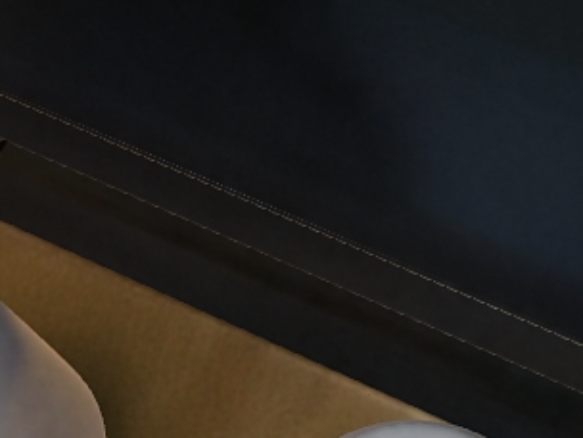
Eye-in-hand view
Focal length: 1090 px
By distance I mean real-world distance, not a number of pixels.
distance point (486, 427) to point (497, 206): 0.40m.
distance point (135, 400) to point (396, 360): 0.63m.
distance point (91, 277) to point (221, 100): 0.27m.
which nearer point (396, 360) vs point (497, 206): Point (497, 206).
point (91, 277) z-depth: 0.30m.
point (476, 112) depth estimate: 0.54m.
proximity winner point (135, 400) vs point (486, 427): Point (135, 400).
